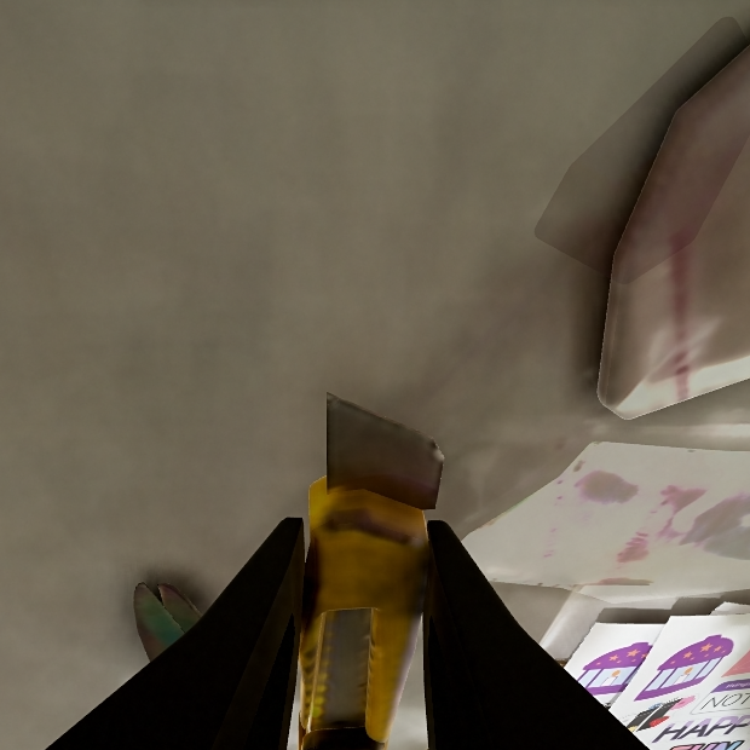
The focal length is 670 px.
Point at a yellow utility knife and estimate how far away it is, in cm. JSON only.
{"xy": [363, 563], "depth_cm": 9.9}
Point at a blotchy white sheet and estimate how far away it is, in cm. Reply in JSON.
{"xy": [664, 520], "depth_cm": 18.4}
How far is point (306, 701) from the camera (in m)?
0.12
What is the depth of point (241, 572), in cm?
8.6
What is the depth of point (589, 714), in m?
0.06
